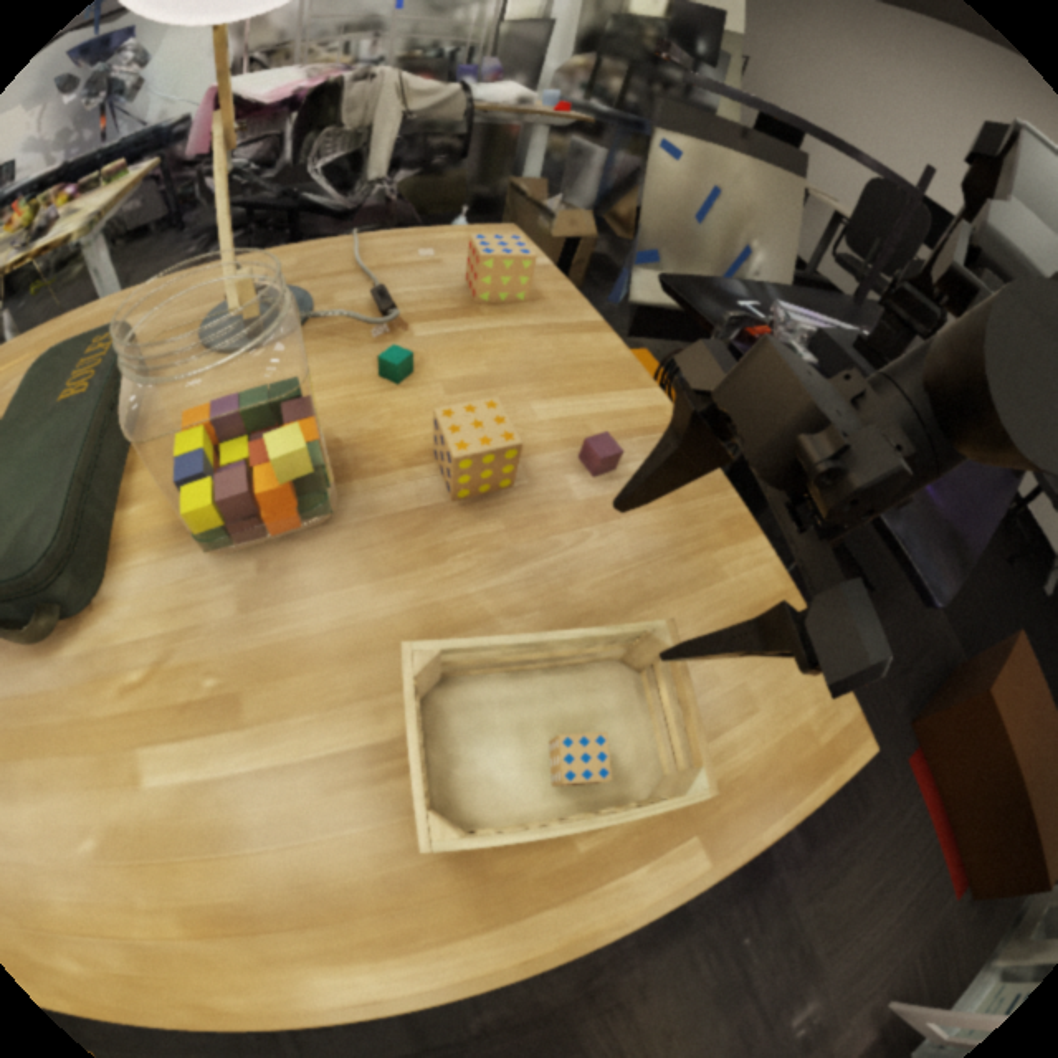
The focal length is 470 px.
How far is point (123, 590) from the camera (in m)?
0.27
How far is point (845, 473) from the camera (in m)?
0.12
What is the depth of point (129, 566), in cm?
28.2
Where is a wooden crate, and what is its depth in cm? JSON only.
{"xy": [495, 797], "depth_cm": 25.0}
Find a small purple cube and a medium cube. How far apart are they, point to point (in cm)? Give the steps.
Small purple cube: at (600, 458), depth ~ 38.3 cm
Medium cube: at (485, 453), depth ~ 33.1 cm
Difference in the image plane ~ 9.0 cm
Depth difference = 38.3 - 33.1 = 5.2 cm
Straight-line distance = sqrt(difference in the image plane**2 + depth difference**2) = sqrt(9.0**2 + 5.2**2) = 10.4 cm
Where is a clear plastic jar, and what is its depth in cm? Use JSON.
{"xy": [194, 338], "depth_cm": 17.6}
